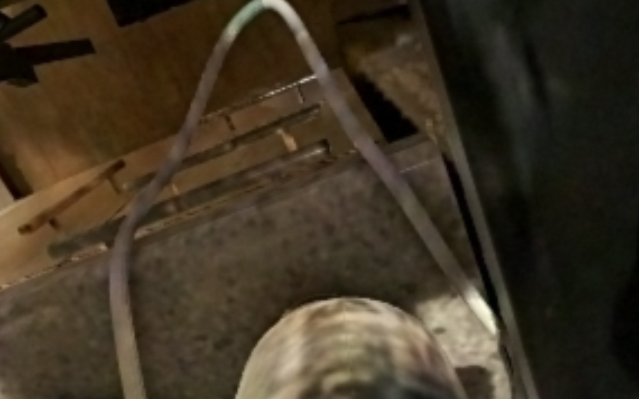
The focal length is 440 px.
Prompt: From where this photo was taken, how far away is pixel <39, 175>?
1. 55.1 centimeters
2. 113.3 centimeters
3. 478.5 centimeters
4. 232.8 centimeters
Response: 2. 113.3 centimeters

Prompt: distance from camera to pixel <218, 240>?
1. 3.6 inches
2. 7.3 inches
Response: 2. 7.3 inches

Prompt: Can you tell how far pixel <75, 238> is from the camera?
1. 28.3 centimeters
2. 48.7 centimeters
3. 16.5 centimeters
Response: 1. 28.3 centimeters

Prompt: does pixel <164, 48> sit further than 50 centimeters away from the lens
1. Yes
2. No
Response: 1. Yes

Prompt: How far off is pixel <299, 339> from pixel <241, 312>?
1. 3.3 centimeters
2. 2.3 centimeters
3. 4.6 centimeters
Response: 3. 4.6 centimeters

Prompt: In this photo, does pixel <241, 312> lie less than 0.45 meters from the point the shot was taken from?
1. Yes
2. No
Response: 1. Yes

